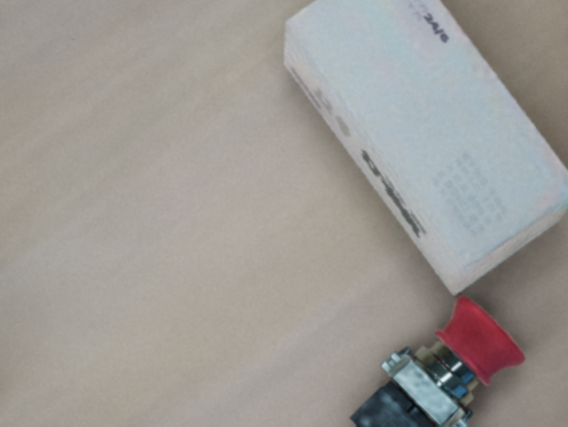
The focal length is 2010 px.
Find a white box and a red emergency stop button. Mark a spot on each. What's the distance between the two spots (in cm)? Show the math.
White box: pixel (472, 214), depth ≈ 80.0 cm
Red emergency stop button: pixel (485, 339), depth ≈ 81.1 cm
Offset in the image plane ≈ 5.2 cm
Depth offset = 81.1 − 80.0 = 1.1 cm
Total distance = √(offset in the image plane² + depth offset²) = √(5.2² + 1.1²) = 5.3 cm
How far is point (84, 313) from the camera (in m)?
0.851
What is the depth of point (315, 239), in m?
0.858
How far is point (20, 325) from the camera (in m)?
0.850
